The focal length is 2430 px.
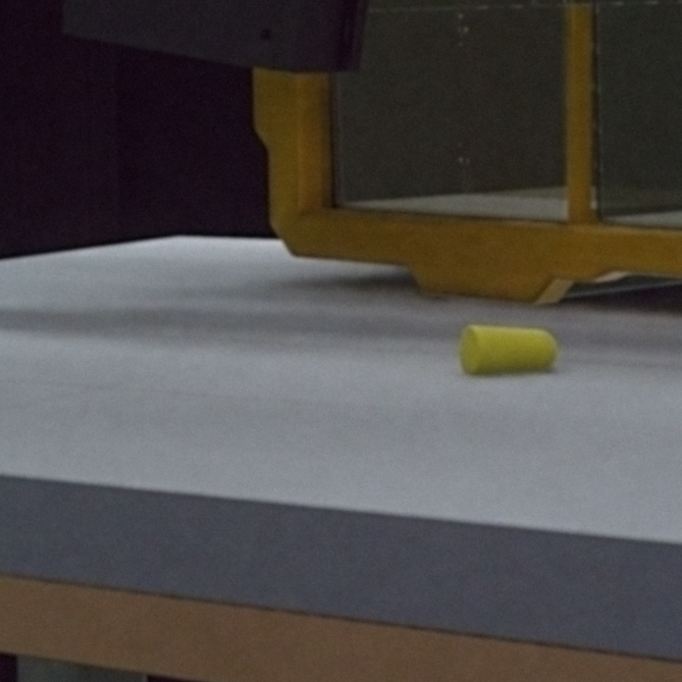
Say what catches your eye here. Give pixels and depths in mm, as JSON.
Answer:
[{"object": "yellow foam earplug", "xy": [498, 357], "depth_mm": 610}]

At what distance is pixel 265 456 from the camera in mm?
497

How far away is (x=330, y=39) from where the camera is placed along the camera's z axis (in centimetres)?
74.4

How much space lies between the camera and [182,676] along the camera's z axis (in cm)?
46.7

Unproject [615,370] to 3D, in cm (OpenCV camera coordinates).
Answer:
(7.0, 0.8, 61.9)

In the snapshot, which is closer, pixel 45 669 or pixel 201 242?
pixel 45 669

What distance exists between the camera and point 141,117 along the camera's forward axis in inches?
80.35

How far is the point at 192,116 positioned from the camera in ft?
6.610

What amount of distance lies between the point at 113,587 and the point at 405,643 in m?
0.065

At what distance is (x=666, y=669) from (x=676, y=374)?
0.204 metres

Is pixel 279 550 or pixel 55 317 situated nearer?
pixel 279 550

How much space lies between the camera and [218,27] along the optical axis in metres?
0.735

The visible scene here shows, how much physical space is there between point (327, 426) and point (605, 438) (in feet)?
0.206

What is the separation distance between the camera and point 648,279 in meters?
0.804

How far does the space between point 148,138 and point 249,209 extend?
11.4 cm

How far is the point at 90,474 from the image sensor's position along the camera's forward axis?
48.0 centimetres

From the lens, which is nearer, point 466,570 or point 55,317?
point 466,570

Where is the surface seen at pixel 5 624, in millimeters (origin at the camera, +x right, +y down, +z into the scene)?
(-68, 57, 488)
